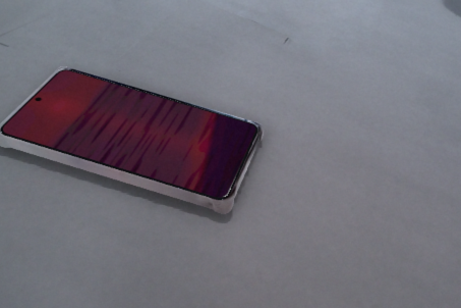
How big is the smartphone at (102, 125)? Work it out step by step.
Real span ~ 16.8 cm
Edges: (23, 101), (246, 170)
Span in the image = sqrt((246 - 23)**2 + (170 - 101)**2) = 233 px
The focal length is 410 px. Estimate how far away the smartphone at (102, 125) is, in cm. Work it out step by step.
Distance from the camera = focal length * real span / span in the image = 410 * 16.8 / 233 = 29.6 cm
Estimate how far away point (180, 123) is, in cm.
30.3
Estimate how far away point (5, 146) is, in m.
0.280
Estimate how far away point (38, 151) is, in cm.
27.6
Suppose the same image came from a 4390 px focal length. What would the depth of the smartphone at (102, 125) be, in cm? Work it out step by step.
Distance from the camera = focal length * real span / span in the image = 4390 * 16.8 / 233 = 316.5 cm
